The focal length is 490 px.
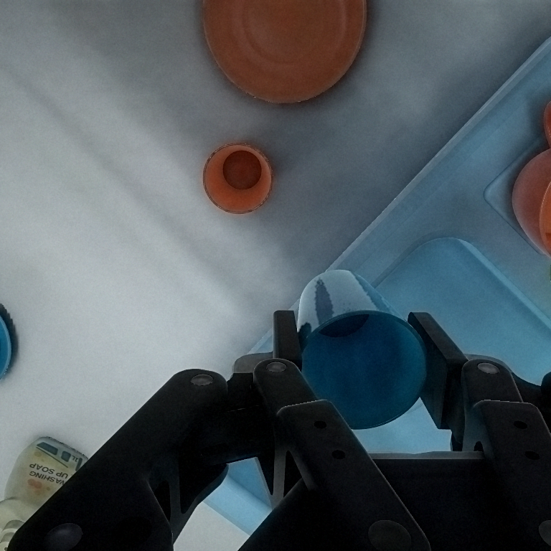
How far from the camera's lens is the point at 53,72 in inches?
12.54

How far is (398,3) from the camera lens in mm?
306

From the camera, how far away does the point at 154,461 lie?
0.091 m

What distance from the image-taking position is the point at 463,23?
309mm

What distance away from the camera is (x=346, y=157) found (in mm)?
335

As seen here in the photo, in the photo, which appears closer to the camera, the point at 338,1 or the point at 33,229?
the point at 338,1

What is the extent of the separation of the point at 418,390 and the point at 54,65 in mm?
302

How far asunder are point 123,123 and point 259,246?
12.3 cm

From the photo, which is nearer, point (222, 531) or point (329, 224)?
point (329, 224)

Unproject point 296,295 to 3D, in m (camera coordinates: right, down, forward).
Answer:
(0.016, 0.015, 0.367)

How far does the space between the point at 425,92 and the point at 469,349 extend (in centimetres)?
17.4

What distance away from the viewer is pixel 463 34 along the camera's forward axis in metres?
0.311

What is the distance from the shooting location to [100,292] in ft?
1.202

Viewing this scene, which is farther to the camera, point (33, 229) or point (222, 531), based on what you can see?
point (222, 531)

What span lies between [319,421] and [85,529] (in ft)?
0.143

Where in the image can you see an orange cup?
(239,163)

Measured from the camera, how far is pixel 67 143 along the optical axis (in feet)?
1.091

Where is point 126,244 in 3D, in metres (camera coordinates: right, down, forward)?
(-0.107, -0.023, 0.355)
